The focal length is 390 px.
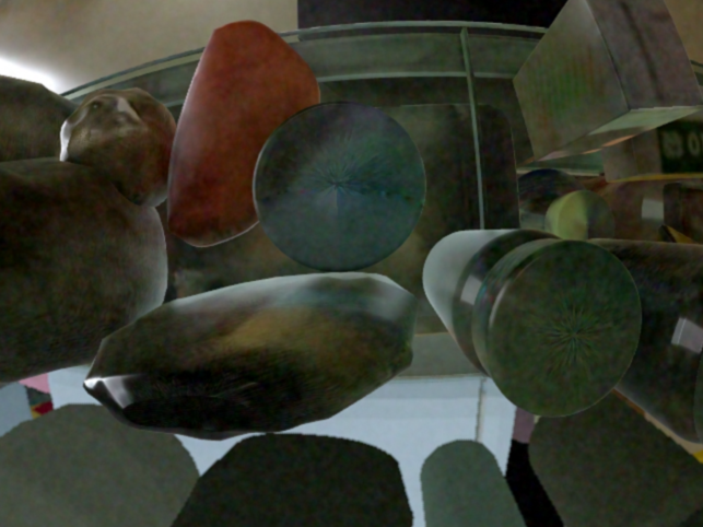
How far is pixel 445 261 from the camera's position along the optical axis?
11.8 centimetres

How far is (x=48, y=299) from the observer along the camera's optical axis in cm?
9.8

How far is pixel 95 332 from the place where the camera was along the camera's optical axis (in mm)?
124

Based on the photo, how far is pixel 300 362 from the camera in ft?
0.205

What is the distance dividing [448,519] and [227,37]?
0.198 meters

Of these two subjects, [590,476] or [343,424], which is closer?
[590,476]

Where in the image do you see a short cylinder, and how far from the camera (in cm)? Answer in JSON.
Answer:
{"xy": [330, 182], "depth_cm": 10.2}

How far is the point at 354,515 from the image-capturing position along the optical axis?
84 millimetres

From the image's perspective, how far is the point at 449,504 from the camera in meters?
0.085

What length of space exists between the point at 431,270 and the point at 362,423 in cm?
6.3

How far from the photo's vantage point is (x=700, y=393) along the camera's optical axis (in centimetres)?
6.1

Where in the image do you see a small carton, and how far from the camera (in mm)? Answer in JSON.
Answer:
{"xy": [614, 74], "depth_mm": 80}

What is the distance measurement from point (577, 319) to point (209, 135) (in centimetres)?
14.6

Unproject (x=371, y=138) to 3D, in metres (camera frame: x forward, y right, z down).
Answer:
(0.101, 0.005, -0.034)

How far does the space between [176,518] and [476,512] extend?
7.8cm

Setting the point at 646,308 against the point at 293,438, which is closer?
the point at 646,308

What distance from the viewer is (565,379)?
2.58 inches

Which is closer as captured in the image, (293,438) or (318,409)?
(318,409)

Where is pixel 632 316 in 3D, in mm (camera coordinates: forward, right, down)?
(63, 57, 10)
